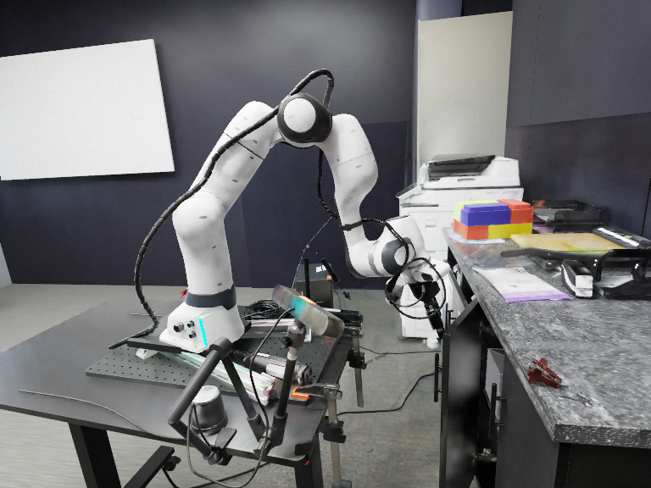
measured distance the dark red staple remover near x=554, y=380 to the yellow big brick near x=498, y=233 (millimeters) = 1093
depth to the yellow big brick near x=498, y=233 (millimeters) = 1677
nearer to lens (the dark red staple remover near x=554, y=380 / the surface at x=389, y=223) = dark red staple remover near x=554, y=380
farther of the blue big brick near x=470, y=219 and the surface at x=7, y=403 = blue big brick near x=470, y=219
larger camera distance the surface at x=607, y=427 or the surface at x=125, y=313 = surface at x=125, y=313
range the blue big brick near x=470, y=219 to the surface at x=7, y=403 (millimeters) = 1663
the surface at x=572, y=341 vs the surface at x=77, y=362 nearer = surface at x=572, y=341
distance the surface at x=280, y=112 to the surface at x=389, y=223 (millimeters) = 384
